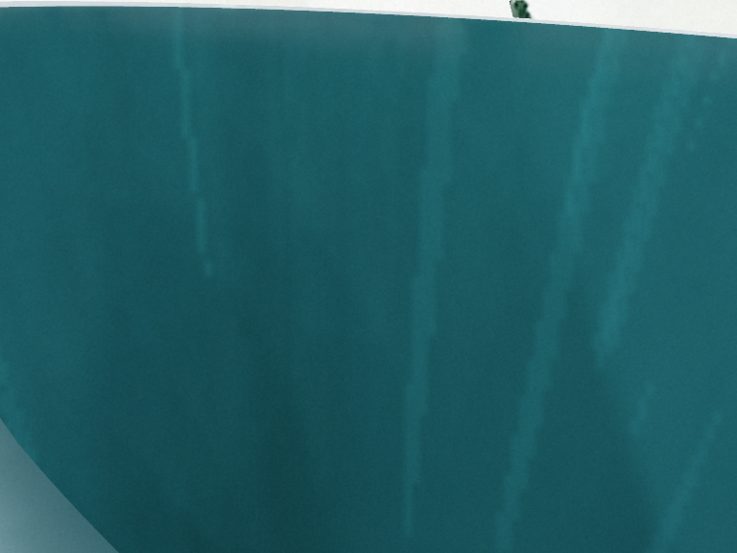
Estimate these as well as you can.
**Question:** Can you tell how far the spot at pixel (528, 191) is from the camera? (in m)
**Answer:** Roughly 0.085 m.

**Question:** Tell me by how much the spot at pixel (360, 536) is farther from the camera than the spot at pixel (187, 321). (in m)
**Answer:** 0.033 m more distance.

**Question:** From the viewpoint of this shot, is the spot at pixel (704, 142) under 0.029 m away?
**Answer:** No

